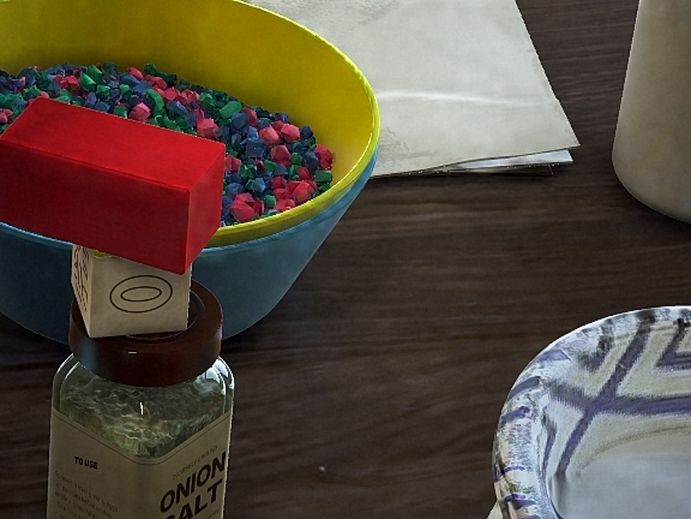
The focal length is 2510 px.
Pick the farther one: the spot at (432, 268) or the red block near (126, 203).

the spot at (432, 268)

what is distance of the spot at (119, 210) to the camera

69.9 cm

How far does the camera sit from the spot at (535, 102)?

105.8 cm

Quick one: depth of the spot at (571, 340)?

74.4 cm

